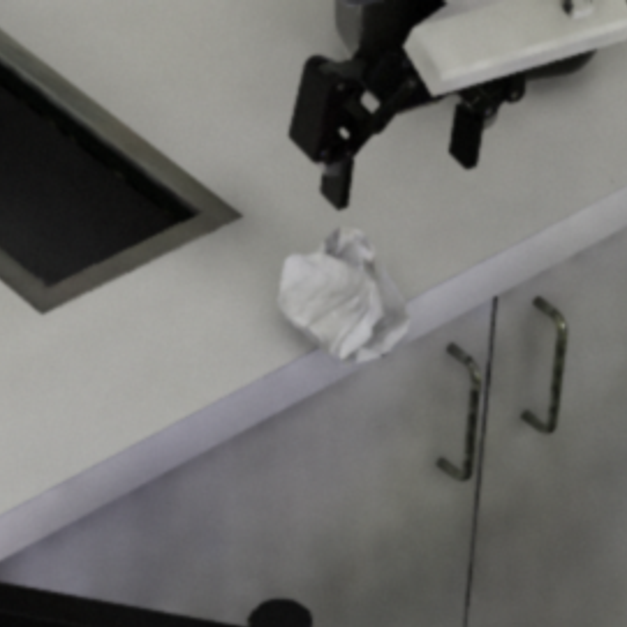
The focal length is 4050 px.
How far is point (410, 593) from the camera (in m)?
2.83
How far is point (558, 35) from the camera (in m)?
2.27
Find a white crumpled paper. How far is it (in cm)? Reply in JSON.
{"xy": [345, 288], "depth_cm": 254.1}
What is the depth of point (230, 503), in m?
2.63
